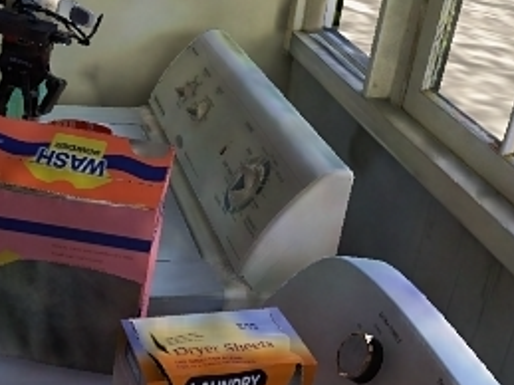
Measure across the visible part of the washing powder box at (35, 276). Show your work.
Actual span: about 26.6 cm
Opposite edges: (22, 358), (61, 127)
Span in the image = sqrt((61 - 22)^2 + (358 - 127)^2) = 234 px
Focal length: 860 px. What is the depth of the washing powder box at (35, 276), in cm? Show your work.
Depth = focal length * actual span / span in the image = 860 * 26.6 / 234 = 97.8 cm
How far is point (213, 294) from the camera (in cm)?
117.0
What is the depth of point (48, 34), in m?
1.156
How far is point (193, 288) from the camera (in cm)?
116.9
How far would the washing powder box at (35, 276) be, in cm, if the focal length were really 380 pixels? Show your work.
Depth = focal length * actual span / span in the image = 380 * 26.6 / 234 = 43.2 cm
